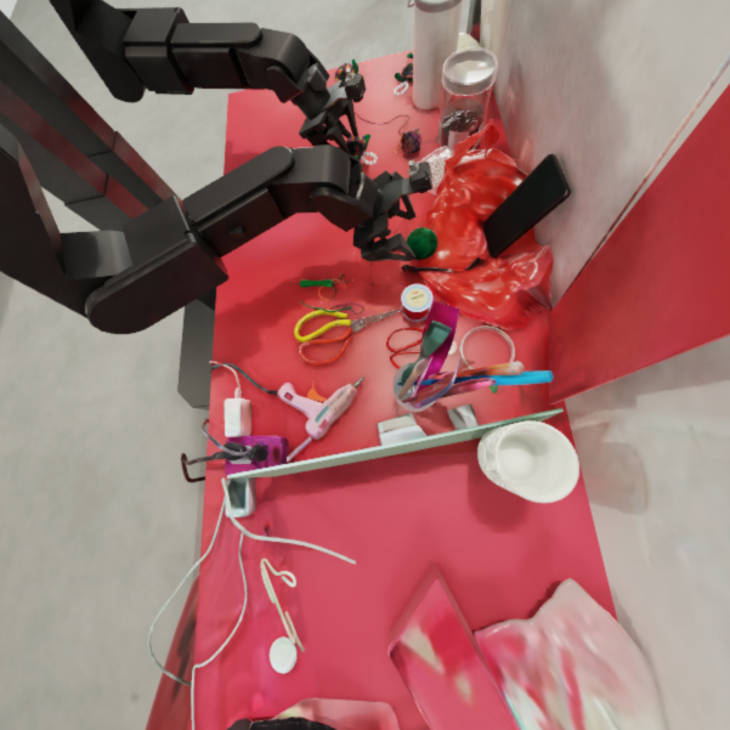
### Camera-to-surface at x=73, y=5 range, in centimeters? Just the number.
42.3

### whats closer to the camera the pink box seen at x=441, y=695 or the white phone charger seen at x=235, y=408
pink box

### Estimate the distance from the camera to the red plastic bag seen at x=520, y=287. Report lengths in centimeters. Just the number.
54.7

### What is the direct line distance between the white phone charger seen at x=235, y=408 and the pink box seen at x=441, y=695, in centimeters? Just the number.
44.5

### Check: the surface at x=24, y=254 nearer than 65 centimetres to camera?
yes

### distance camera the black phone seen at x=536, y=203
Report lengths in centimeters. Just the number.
50.0

